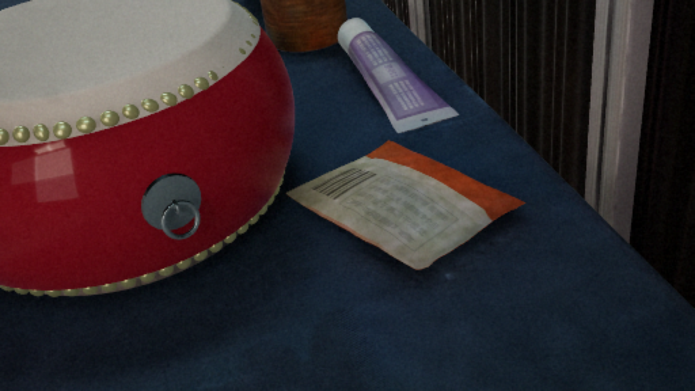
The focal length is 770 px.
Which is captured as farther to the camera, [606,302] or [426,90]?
[426,90]

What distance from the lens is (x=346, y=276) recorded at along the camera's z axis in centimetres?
42.7

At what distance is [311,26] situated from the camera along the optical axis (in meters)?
0.696

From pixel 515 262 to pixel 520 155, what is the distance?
0.379ft

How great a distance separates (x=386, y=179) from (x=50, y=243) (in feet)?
0.660

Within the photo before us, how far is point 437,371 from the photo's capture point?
1.180 feet

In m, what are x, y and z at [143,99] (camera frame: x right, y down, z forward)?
(-0.102, -0.048, 0.382)

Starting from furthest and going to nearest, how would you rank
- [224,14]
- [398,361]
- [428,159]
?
[428,159], [224,14], [398,361]

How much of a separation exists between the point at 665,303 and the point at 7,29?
16.00 inches

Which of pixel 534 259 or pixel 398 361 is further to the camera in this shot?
pixel 534 259

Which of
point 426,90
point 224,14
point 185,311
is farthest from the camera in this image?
point 426,90

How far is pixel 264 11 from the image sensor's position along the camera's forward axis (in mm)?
710

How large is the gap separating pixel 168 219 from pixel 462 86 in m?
0.301

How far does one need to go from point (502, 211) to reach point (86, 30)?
0.265 metres

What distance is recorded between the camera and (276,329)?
397mm

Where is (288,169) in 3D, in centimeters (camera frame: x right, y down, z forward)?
(-4.1, -1.8, 53.4)

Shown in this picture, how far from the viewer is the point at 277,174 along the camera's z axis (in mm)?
458

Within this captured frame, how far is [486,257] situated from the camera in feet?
1.400

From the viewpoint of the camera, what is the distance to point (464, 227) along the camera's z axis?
0.444 meters

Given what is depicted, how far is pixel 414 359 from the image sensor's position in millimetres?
368

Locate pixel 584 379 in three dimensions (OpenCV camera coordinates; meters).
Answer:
(0.107, 0.083, 0.345)

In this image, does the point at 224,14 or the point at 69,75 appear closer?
the point at 69,75

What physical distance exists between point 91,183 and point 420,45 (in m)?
0.392
